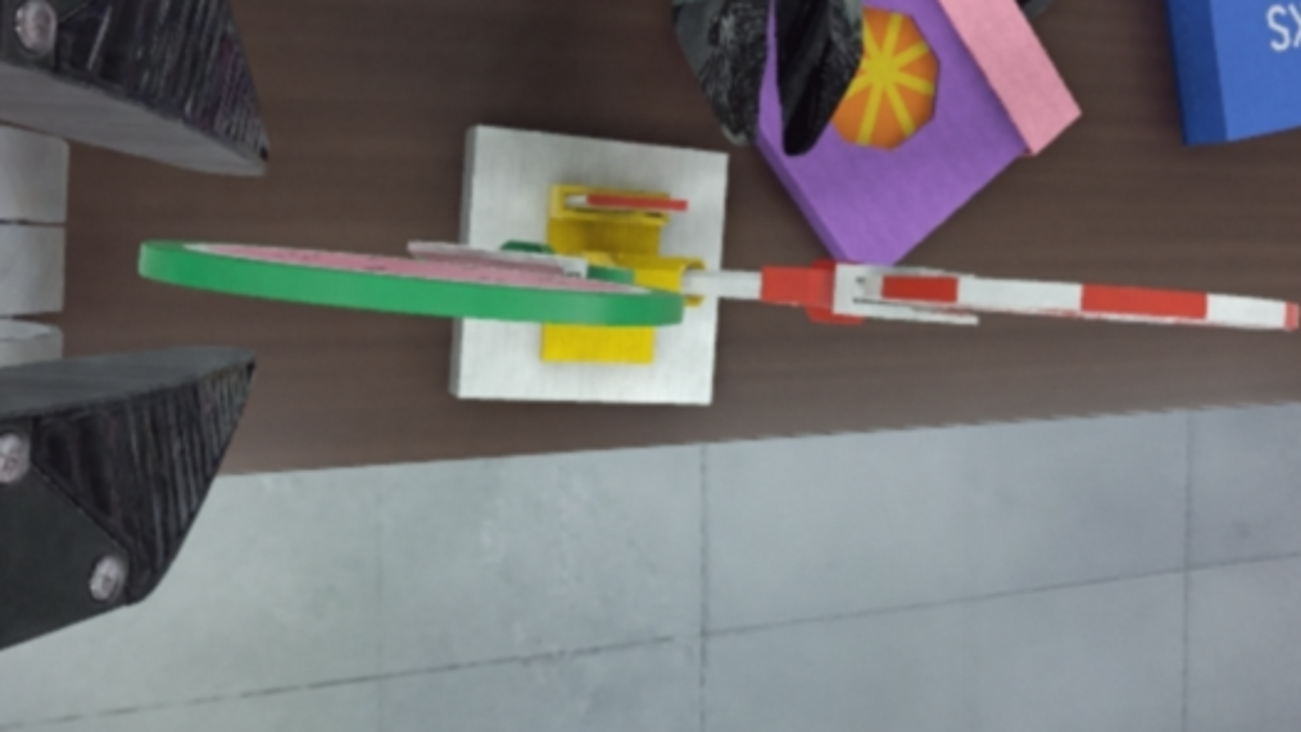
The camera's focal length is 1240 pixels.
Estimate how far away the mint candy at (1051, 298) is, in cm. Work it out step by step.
Physical span ≈ 12.3 cm
Endpoints: (865, 286), (1298, 315)
Span in the image = √((1298 - 865)² + (315 - 286)²) = 434 px
Depth = focal length × physical span / span in the image = 1240 × 12.3 / 434 = 35.1 cm
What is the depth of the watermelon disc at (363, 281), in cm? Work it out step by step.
Physical span ≈ 12.1 cm
Endpoints: (139, 261), (684, 310)
Span in the image = √((684 - 139)² + (310 - 261)²) = 547 px
Depth = focal length × physical span / span in the image = 1240 × 12.1 / 547 = 27.4 cm
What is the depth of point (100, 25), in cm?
13.6
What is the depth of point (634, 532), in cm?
151.1
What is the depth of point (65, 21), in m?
0.130
